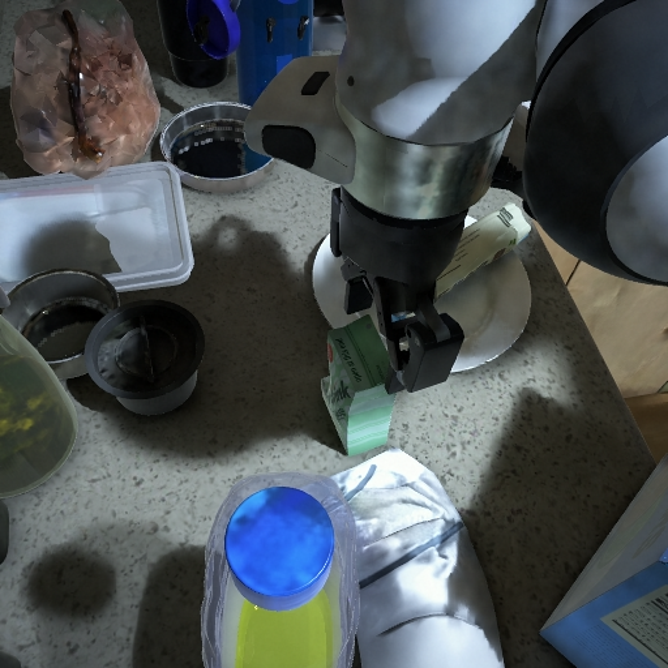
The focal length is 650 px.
closest to lens, the steel bowl located at 200,137 or the plastic bag located at 84,68 = the plastic bag
nearer to lens (the surface at 365,325 / the surface at 562,244) = the surface at 562,244
the small green carton located at 364,368 → the steel bowl located at 200,137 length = 448 millimeters
distance the surface at 365,325 to the plastic bag located at 84,68 = 412 millimeters
the dark grey container located at 148,359 camera distance = 549 millimeters
